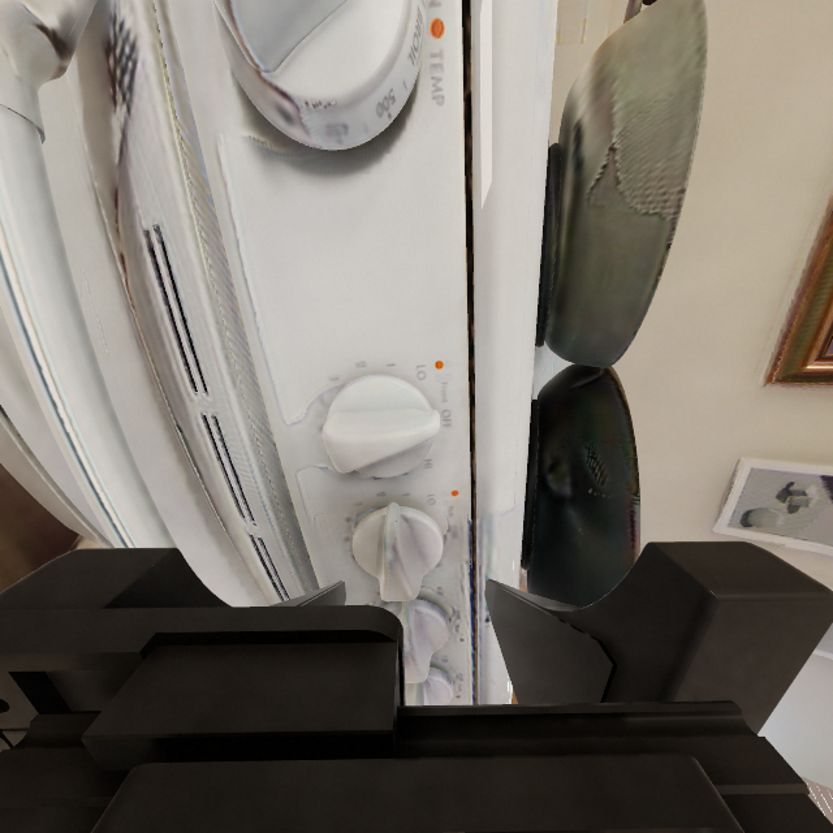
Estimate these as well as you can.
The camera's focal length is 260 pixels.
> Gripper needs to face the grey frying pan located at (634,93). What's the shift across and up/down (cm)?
9.8 to the right; 23.0 up
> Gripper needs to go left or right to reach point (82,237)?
left
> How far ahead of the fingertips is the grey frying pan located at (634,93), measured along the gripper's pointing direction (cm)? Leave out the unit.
4.9
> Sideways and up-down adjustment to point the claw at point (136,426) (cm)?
20.6 to the left; 6.3 up
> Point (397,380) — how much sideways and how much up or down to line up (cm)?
0.8 to the left; 10.9 up
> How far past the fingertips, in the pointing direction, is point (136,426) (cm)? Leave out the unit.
7.9
